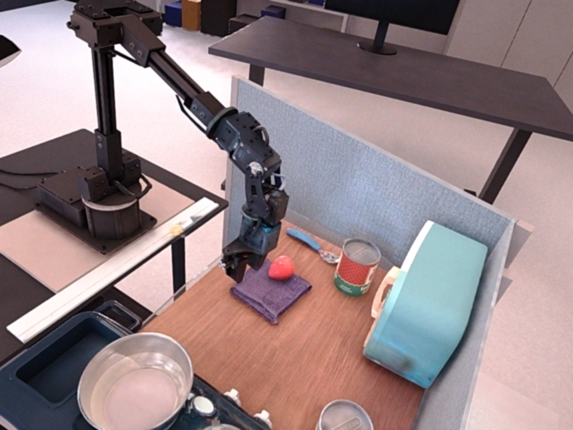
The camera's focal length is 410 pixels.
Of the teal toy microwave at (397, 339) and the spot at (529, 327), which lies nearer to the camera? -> teal toy microwave at (397, 339)
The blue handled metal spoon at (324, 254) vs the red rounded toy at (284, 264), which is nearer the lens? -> red rounded toy
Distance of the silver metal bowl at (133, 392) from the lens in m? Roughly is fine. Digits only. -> 0.49
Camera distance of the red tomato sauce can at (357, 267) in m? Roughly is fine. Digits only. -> 0.68
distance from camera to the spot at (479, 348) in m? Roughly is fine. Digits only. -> 0.42
